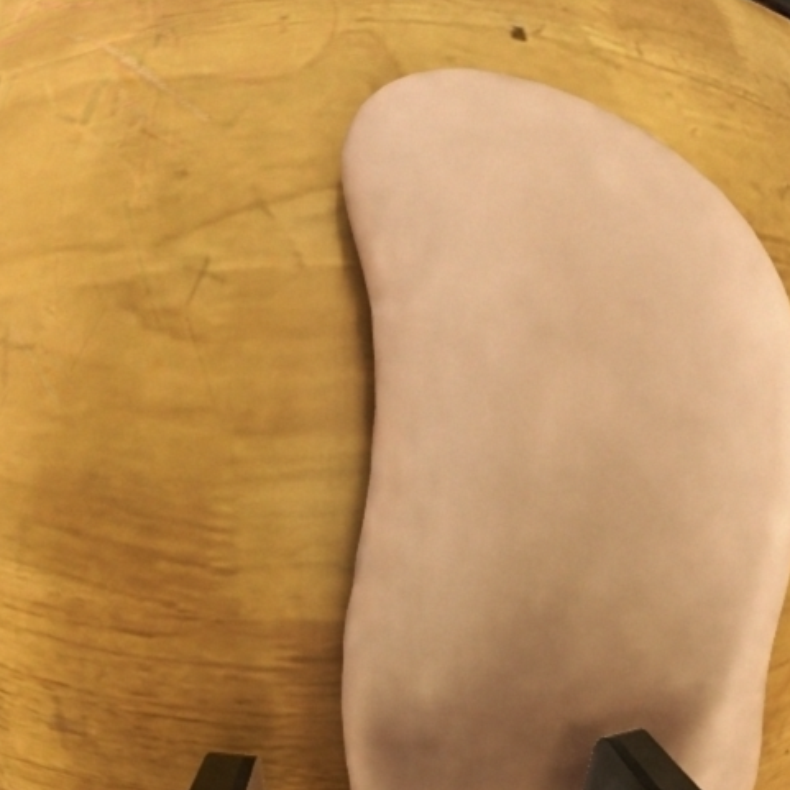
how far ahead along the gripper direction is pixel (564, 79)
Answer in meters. Around 0.039 m forward.
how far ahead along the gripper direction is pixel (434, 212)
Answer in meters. Around 0.008 m forward.
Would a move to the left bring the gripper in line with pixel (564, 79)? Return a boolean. False
